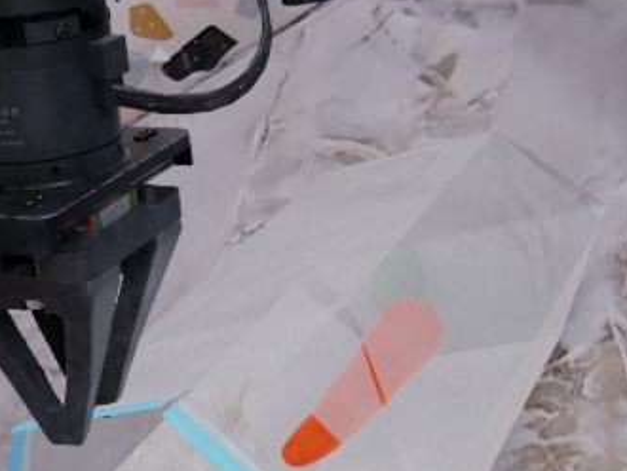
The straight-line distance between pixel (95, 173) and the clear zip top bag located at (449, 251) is 20.8 cm.
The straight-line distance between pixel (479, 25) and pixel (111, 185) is 51.2 cm.
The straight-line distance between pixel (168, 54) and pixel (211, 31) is 3.8 cm.
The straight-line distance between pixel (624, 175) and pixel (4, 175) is 45.0 cm.
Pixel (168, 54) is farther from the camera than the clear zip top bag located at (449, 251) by 46.5 cm.
